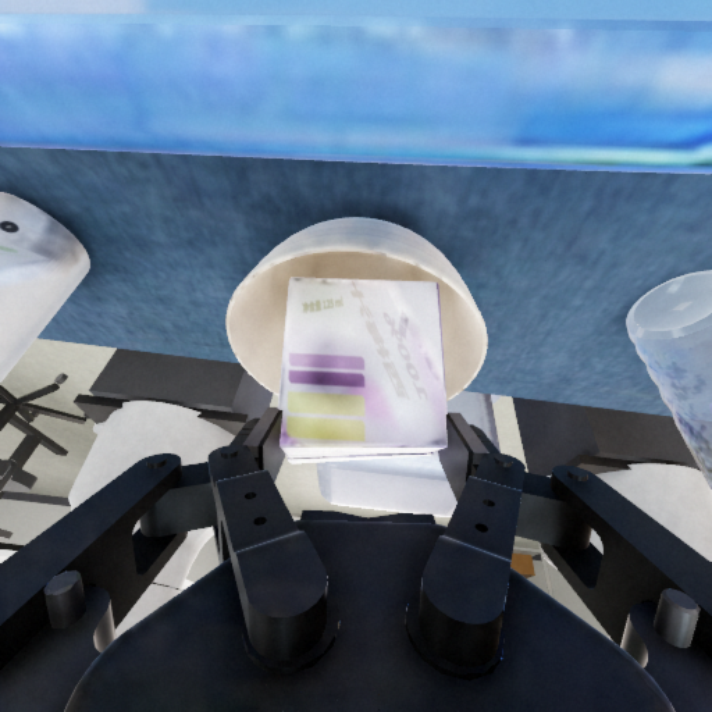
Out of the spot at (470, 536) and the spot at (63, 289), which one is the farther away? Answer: In terms of distance to the camera, between the spot at (470, 536) and the spot at (63, 289) the larger belongs to the spot at (63, 289).
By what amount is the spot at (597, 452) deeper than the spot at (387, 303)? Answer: The difference in camera distance, the spot at (597, 452) minus the spot at (387, 303), is 7.4 inches.
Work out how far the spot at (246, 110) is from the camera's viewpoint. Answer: From the lens, the spot at (246, 110) is about 2.1 inches away.
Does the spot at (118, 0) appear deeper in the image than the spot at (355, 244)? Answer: no
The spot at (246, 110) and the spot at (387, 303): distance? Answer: Straight-line distance, the spot at (246, 110) to the spot at (387, 303): 4.4 inches.
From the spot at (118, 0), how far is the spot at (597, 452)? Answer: The segment joining the spot at (118, 0) and the spot at (597, 452) has a length of 16.8 inches.
